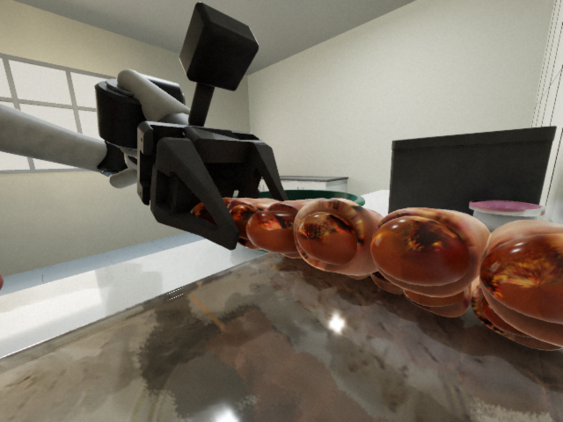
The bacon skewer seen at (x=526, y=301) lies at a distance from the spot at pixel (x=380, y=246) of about 0.036 meters.
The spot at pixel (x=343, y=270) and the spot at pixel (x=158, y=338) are 0.120 meters apart.
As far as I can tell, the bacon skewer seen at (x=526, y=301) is 0.057 meters from the camera.
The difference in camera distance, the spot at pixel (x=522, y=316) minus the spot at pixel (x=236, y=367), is -0.051 meters.
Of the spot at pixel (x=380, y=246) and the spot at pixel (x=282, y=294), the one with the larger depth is the spot at pixel (x=282, y=294).
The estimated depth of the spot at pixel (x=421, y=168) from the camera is 0.696 meters.
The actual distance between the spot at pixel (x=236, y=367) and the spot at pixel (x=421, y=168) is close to 0.765 meters.
